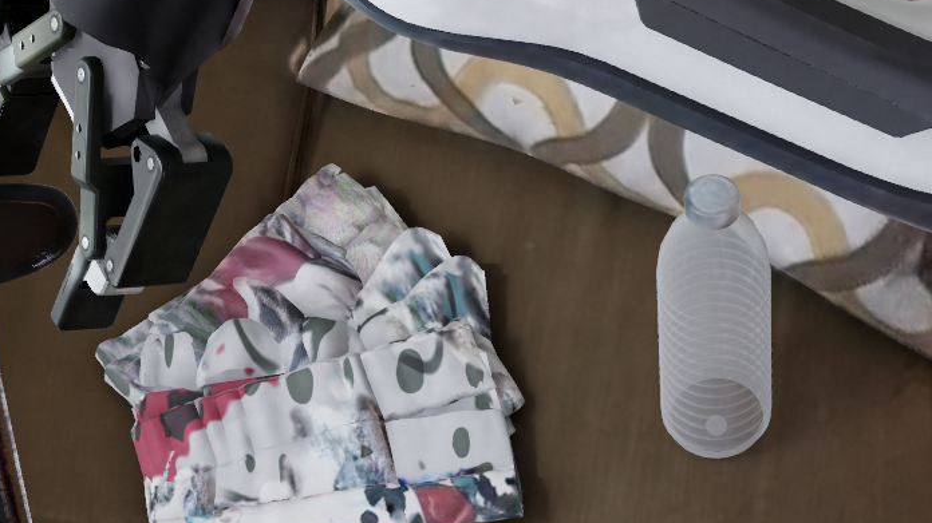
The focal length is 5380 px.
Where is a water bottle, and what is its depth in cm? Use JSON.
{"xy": [734, 309], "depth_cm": 284.5}
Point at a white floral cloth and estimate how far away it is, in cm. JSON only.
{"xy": [244, 409], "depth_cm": 296.8}
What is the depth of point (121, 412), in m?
3.022
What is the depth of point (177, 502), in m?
2.960
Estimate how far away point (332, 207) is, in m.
3.074
